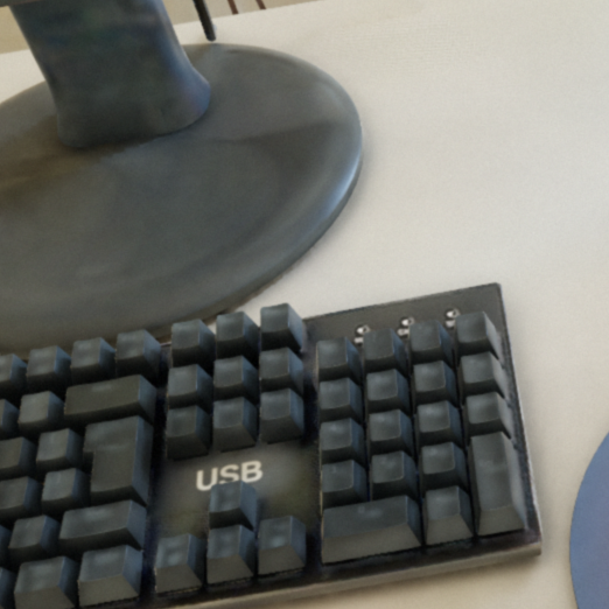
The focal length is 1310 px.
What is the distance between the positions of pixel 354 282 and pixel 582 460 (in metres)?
0.150

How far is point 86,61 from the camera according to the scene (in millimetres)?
677

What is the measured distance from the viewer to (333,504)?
50.1 cm

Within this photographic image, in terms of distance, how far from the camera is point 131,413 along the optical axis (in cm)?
55.2

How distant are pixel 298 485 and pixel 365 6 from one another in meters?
0.359

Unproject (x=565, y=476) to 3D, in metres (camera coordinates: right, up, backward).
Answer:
(0.101, -0.067, -0.509)

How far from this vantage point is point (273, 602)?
50.6 cm

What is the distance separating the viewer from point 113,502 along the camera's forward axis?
20.86 inches

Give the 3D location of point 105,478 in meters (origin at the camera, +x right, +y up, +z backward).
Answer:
(-0.076, -0.066, -0.531)

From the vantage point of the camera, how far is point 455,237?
0.617 m

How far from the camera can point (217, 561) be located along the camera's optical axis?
49.4 cm

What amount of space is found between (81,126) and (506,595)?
357 mm

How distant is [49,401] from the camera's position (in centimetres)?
56.1

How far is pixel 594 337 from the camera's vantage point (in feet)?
1.814

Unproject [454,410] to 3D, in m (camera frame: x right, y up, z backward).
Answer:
(0.059, -0.041, -0.515)
